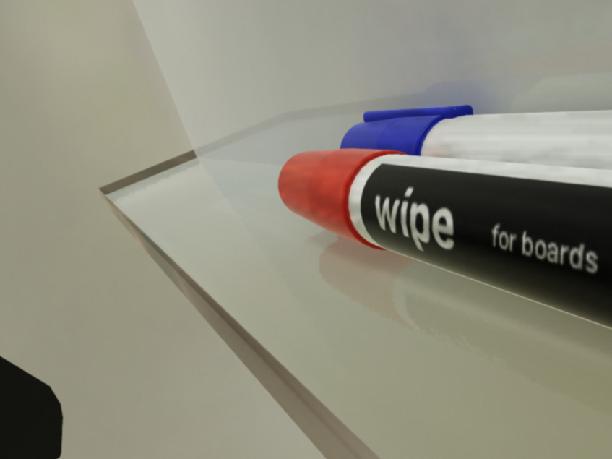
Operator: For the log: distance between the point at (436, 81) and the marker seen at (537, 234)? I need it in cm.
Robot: 8.8
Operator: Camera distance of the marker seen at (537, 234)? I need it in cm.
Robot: 7.9
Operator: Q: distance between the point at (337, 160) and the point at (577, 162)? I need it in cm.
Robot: 4.9
